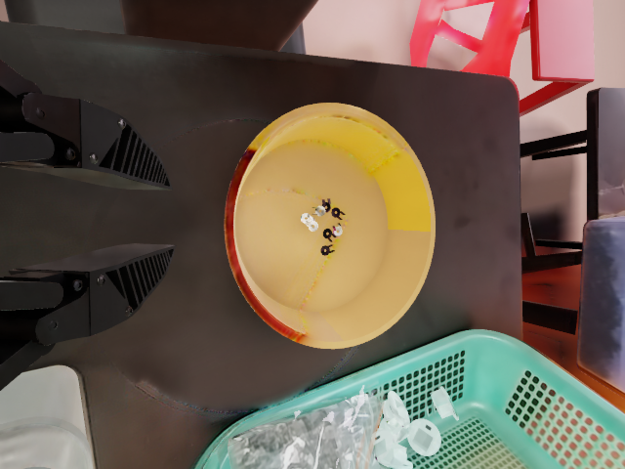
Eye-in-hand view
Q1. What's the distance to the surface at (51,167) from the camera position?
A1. 10.9 centimeters

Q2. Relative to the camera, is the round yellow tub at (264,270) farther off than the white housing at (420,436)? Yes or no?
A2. No

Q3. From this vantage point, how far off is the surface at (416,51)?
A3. 104.6 centimeters

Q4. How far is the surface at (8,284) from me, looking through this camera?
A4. 8.3 centimeters

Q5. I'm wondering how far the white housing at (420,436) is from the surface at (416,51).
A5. 106.5 centimeters

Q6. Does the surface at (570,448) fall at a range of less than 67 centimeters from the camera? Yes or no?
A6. Yes

